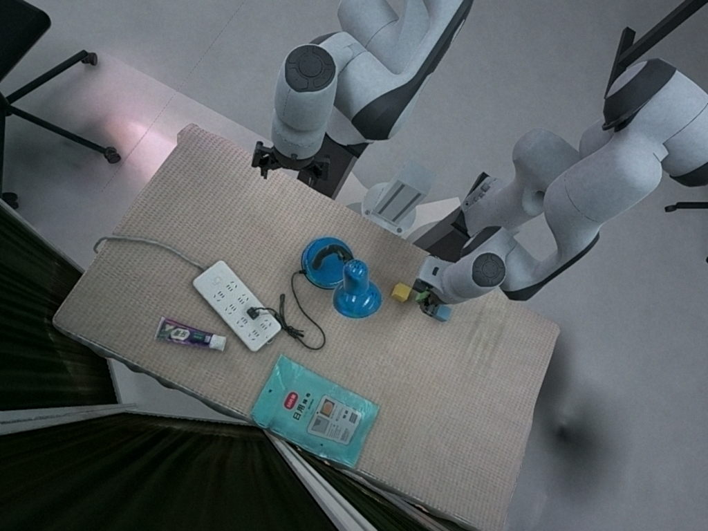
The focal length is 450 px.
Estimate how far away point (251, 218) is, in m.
1.181
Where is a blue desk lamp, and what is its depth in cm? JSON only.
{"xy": [350, 278], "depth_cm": 95.4}
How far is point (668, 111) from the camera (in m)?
0.657
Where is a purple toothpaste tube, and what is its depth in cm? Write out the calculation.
Location: (192, 337)
Opposite edges: (157, 328), (210, 341)
Size in the image = √((210 − 157)² + (341 − 328)²) = 55 px
Actual size ≈ 13.0 cm
Depth = focal length × actual size ÷ size in the image = 450 × 13.0 ÷ 55 = 106.4 cm
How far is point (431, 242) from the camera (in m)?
1.508
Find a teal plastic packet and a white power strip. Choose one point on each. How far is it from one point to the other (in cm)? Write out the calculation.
Teal plastic packet: pixel (328, 406), depth ≈ 108.5 cm
White power strip: pixel (233, 299), depth ≈ 108.8 cm
Difference across the image ≈ 34.4 cm
Depth difference = 108.8 − 108.5 = 0.3 cm
Total distance = √(difference across the image² + depth difference²) = √(34.4² + 0.3²) = 34.4 cm
